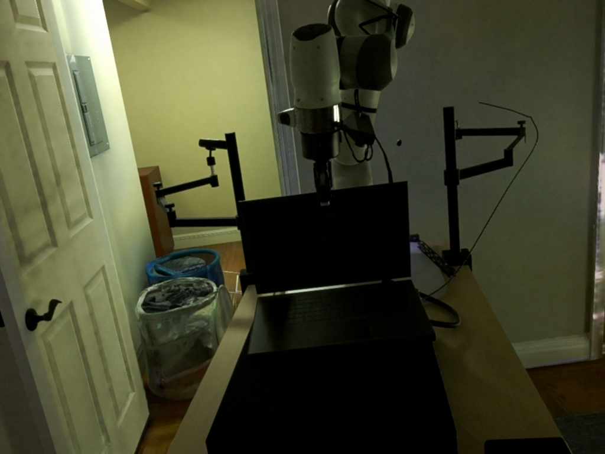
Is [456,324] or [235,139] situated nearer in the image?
[456,324]

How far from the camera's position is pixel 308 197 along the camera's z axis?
106.4cm

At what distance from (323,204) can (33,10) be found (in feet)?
4.63

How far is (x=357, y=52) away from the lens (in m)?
0.96

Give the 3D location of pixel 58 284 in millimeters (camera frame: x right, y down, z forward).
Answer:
(-799, 187, 1751)

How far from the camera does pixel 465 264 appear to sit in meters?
1.50

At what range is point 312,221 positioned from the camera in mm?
1089

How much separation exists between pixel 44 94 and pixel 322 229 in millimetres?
1258

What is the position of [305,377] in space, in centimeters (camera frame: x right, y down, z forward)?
(0.4, 25.1, 89.3)

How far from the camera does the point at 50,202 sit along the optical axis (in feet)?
5.79

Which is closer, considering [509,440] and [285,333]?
[509,440]

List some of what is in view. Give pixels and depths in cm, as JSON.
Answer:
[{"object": "laptop", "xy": [367, 215], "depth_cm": 108.5}]

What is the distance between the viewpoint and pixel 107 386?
6.722 ft

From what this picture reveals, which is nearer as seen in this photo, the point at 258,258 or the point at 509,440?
the point at 509,440

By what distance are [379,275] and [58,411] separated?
1.14 meters

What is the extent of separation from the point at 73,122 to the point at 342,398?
1.67 m

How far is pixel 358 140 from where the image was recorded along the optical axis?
0.95 meters

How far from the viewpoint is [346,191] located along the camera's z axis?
1.06 m
